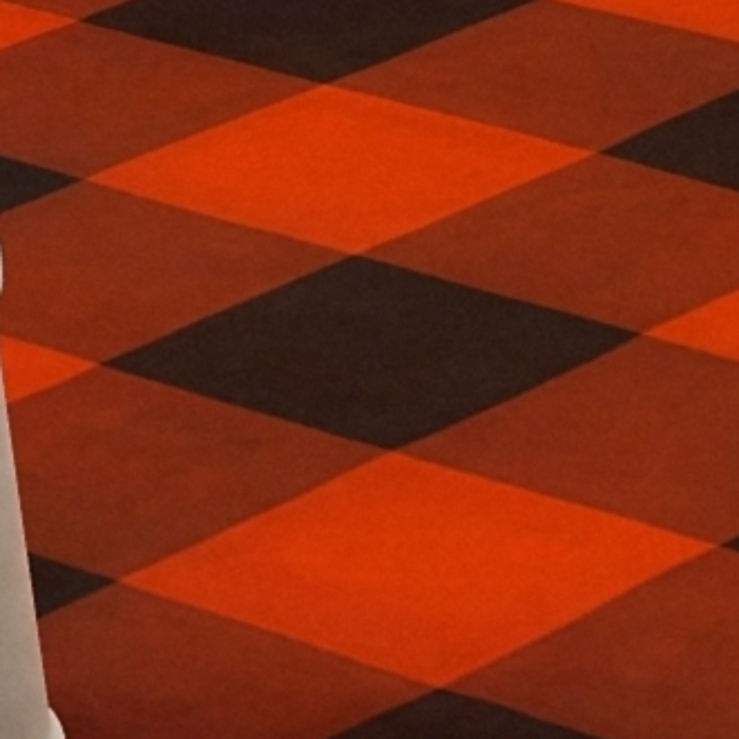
Pick the nearer of the point at (440, 255) and the point at (474, 684). The point at (474, 684)
How far is the point at (443, 545) from where the picture was taken? Give it in cm. 62.8 centimeters
Depth reading at the point at (27, 635)? Give it in cm. 57.0 centimeters
How far from the camera would you say the point at (670, 365) is? Give it in cm. 67.2 centimeters
how far away is the point at (507, 260) from the camera in this shot
Give it in cm. 70.3 centimeters
